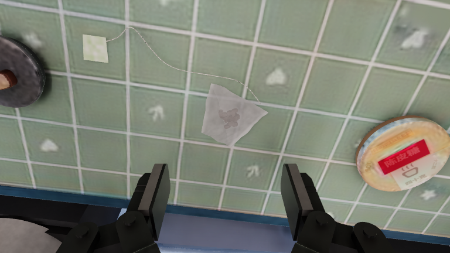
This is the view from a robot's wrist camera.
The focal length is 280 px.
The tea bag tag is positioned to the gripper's left.
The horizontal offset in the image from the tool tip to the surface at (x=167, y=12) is 43mm to the left.
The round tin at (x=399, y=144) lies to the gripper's right.
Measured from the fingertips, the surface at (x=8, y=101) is 195mm away.
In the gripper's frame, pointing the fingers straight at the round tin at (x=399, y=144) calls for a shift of 155mm to the right and 31mm down.
